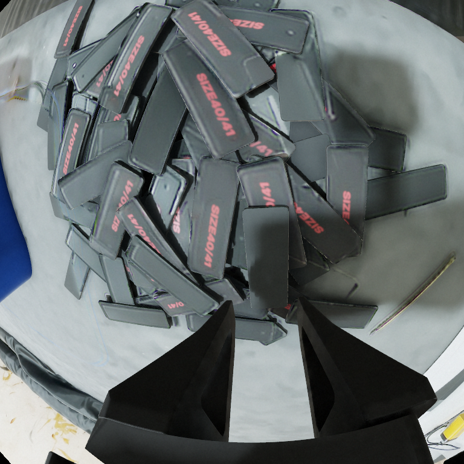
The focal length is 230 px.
Find the true width of the black label near (269,284). In m, please. Answer in a sentence.
The black label near (269,284) has a width of 0.023 meters.
